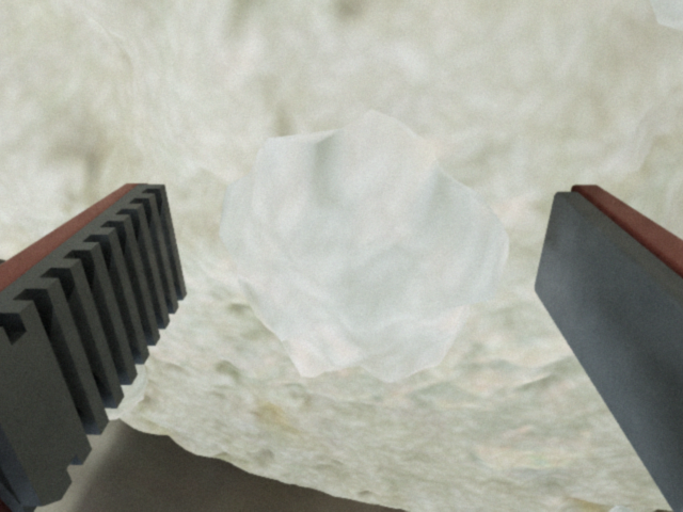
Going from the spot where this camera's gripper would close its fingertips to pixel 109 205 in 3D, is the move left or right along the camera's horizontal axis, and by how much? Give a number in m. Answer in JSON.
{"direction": "left", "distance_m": 0.035}

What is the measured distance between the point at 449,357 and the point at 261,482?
158 mm

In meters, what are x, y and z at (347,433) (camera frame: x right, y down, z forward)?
(0.002, 0.060, 0.155)

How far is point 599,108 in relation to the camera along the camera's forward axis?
6.9cm

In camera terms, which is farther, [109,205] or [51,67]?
[51,67]

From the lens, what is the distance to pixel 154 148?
9.8 cm

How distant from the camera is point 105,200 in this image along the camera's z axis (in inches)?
2.58

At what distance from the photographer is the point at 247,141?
3.31 inches

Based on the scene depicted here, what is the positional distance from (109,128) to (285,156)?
64 millimetres

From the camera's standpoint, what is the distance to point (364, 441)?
156 mm

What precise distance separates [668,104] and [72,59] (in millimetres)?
122

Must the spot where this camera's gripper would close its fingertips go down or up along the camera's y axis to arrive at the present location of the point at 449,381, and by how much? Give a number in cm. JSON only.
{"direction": "down", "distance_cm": 3.6}

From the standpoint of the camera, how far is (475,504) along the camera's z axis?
172mm

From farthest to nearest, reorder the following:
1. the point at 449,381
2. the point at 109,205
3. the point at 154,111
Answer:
the point at 449,381, the point at 154,111, the point at 109,205

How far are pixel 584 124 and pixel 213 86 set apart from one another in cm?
6.1

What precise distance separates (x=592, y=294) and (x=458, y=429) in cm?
9.4

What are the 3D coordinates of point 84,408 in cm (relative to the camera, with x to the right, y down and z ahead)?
(-2.8, 1.7, 5.1)

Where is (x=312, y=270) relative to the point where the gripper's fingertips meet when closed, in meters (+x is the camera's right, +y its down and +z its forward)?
(-0.007, 0.004, -0.015)

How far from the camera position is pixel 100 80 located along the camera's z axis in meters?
0.11

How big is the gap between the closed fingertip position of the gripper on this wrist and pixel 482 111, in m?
0.03

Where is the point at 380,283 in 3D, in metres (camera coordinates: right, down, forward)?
(0.005, 0.004, 0.061)

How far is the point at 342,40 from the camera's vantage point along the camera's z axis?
69mm

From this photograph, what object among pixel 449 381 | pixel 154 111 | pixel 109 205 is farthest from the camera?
pixel 449 381

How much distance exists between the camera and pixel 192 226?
0.10m

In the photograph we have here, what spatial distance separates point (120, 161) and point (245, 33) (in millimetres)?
50

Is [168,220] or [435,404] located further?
[435,404]
